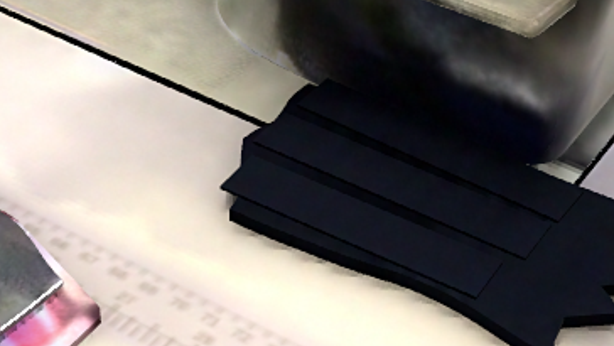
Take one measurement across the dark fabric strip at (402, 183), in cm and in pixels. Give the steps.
Physical size: about 8.7 cm
Edges: (267, 126), (539, 242)
Apparent size = sqrt((539 - 267)^2 + (242 - 126)^2) = 296 px
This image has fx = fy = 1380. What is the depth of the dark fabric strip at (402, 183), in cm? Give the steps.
Depth = focal length * physical size / apparent size = 1380 * 8.7 / 296 = 40.6 cm
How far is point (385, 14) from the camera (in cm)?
40.6
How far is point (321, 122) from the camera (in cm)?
41.2
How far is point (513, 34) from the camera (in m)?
0.384
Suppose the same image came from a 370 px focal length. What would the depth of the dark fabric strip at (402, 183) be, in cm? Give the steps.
Depth = focal length * physical size / apparent size = 370 * 8.7 / 296 = 10.9 cm
